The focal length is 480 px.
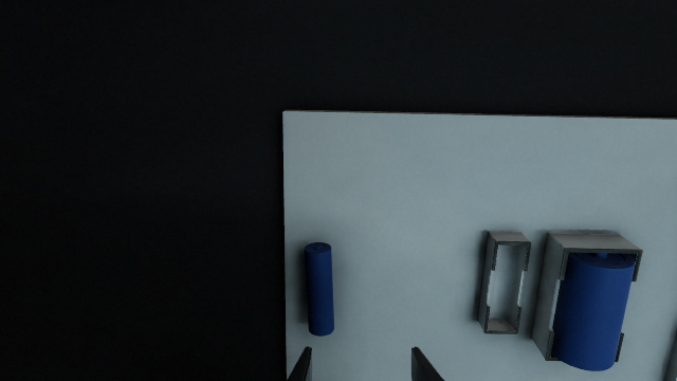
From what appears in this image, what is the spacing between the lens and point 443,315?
272 mm

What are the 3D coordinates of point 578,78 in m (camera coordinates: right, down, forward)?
(0.120, -0.056, 0.239)

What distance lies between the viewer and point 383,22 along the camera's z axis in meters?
0.23

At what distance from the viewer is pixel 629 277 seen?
9.09 inches

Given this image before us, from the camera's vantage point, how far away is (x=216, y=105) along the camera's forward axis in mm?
244

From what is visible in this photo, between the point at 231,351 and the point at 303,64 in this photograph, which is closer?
the point at 303,64

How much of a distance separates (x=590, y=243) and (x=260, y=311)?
0.18 m

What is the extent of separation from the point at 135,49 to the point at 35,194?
3.90 inches

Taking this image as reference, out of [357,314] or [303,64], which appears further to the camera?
[357,314]

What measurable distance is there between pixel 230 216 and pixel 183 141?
0.05 meters

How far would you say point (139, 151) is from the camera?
9.90 inches

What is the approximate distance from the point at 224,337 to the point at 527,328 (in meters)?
0.18

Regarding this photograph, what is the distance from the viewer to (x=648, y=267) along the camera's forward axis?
26.2 cm

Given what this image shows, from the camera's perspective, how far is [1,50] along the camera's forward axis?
0.24 m

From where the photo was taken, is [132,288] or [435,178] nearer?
[435,178]

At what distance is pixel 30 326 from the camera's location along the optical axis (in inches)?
11.15

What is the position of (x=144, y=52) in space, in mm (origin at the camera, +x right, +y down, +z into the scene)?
(-96, -68, 237)
